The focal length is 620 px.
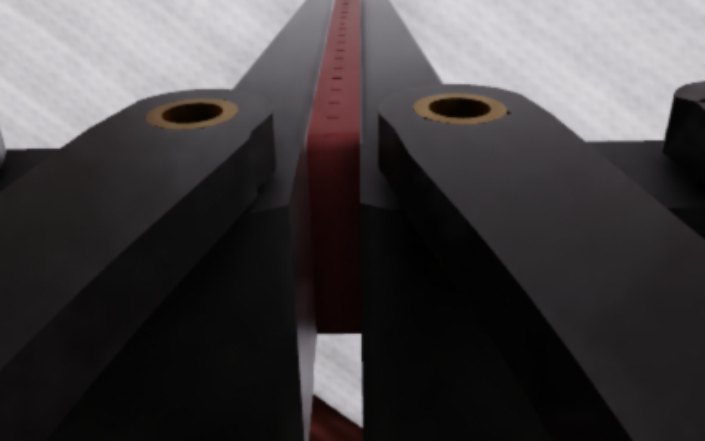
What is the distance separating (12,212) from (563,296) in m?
0.025

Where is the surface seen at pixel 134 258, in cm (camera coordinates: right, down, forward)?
(-0.9, 0.2, 2.7)

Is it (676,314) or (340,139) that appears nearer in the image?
(676,314)

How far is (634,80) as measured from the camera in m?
0.129

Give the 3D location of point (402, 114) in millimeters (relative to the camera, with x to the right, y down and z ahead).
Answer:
(3, -7, 39)

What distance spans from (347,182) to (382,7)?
0.053 meters

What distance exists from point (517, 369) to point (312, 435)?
148 millimetres

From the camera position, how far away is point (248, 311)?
0.138ft

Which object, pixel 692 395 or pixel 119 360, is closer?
pixel 692 395

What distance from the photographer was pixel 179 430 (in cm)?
4.8

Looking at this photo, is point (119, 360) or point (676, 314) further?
point (119, 360)

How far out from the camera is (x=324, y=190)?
5.4 centimetres

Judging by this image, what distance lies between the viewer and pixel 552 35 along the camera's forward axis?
0.421ft

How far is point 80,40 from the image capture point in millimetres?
138

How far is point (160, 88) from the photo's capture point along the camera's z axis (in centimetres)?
13.9

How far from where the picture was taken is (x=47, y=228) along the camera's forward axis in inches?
1.09

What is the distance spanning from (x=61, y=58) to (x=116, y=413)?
11.7 centimetres

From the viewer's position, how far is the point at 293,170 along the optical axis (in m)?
0.044

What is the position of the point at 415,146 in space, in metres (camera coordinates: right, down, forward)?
(0.003, -0.004, 0.035)

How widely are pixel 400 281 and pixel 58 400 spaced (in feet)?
0.074
